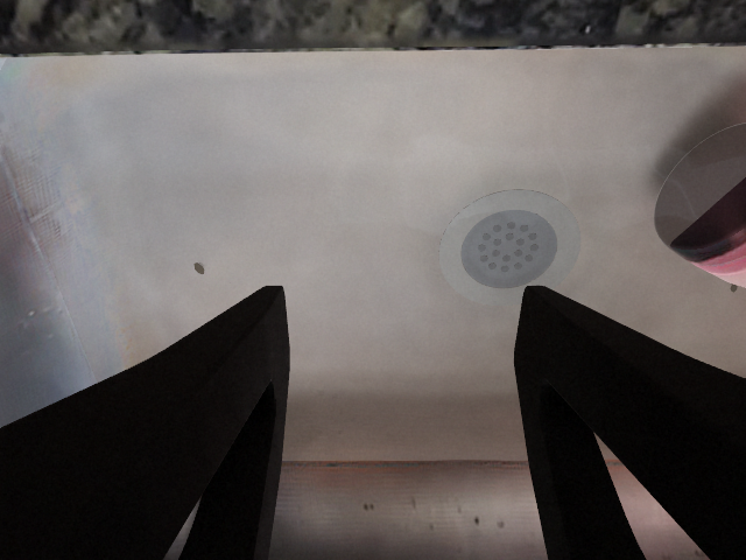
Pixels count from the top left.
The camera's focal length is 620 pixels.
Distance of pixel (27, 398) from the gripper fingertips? 308 mm
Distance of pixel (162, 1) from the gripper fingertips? 119 mm
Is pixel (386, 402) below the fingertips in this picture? yes
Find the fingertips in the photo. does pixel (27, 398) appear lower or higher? lower
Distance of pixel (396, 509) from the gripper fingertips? 341 mm
